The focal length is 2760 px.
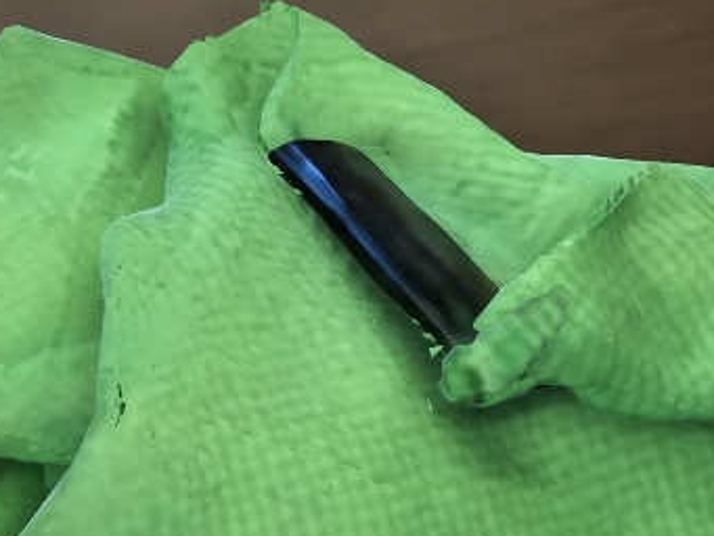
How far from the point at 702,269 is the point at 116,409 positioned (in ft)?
0.219

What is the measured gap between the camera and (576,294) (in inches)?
11.43

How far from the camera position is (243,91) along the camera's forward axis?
0.340 meters

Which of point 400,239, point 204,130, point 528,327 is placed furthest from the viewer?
point 204,130

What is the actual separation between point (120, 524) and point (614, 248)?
6.1cm

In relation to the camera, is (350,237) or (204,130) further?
(204,130)

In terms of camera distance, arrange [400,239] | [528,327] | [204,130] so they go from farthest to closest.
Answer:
[204,130], [400,239], [528,327]

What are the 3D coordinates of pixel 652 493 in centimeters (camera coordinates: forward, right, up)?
(30.5, 3.3, -2.5)

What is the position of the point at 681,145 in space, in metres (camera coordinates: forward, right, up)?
(0.368, 0.043, 0.016)

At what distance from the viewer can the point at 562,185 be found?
326 mm

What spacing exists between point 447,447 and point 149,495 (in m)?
0.034

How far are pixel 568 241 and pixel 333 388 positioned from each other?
29 mm

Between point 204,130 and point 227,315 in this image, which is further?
point 204,130

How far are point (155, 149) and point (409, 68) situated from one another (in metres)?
0.048

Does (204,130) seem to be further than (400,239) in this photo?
Yes

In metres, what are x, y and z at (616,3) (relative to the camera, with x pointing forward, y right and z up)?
(0.383, 0.036, 0.037)

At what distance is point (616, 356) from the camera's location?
29.3cm

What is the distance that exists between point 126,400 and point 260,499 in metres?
0.017

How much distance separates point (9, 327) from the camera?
318mm

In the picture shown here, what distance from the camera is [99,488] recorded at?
0.280 metres

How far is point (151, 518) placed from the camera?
0.281 m

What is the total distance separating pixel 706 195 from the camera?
0.311 meters

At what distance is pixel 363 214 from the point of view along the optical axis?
1.023 ft
